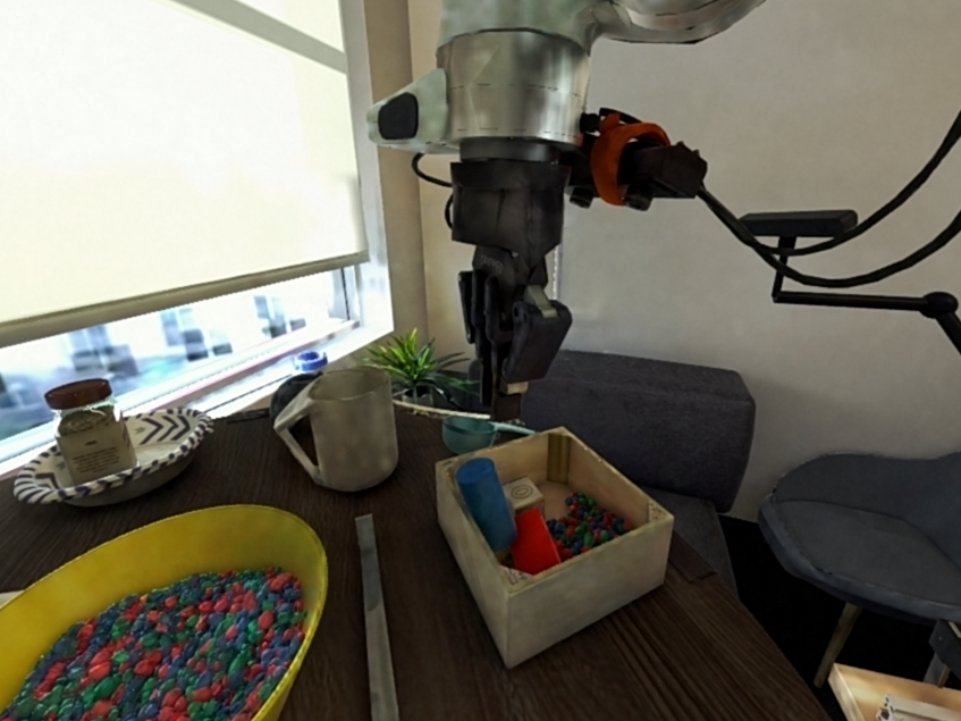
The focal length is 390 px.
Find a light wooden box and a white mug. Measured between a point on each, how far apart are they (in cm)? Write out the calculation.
Light wooden box: pixel (561, 593), depth: about 24.0 cm
White mug: pixel (355, 424), depth: about 36.2 cm
Offset across the image: about 18.3 cm
Depth offset = 36.2 - 24.0 = 12.2 cm
Total distance = sqrt(offset across the image^2 + depth offset^2) = sqrt(18.3^2 + 12.2^2) = 22.0 cm
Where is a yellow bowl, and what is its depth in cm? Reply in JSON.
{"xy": [64, 597], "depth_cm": 22.9}
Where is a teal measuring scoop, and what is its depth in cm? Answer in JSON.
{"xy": [479, 434], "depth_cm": 41.4}
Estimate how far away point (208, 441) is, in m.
0.477
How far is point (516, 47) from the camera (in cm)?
18.9
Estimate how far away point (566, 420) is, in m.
1.361
